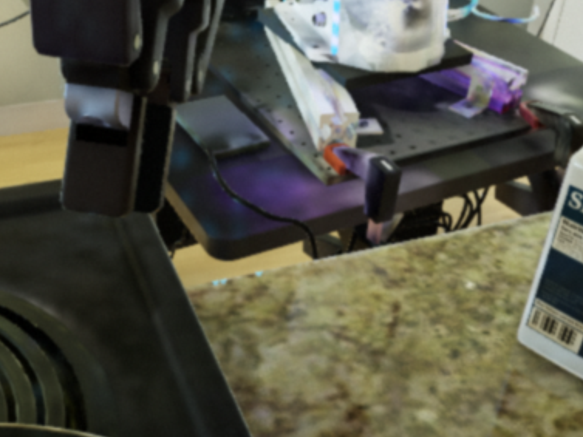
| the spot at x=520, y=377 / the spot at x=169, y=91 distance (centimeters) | 28.2 |
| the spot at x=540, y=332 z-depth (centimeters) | 47.0 |
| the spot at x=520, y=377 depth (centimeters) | 46.6 |
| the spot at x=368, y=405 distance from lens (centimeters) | 44.2 |
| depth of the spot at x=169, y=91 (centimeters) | 28.4 |
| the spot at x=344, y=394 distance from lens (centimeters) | 44.7 |
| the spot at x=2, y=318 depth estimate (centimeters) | 39.3 |
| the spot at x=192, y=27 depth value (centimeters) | 27.6 |
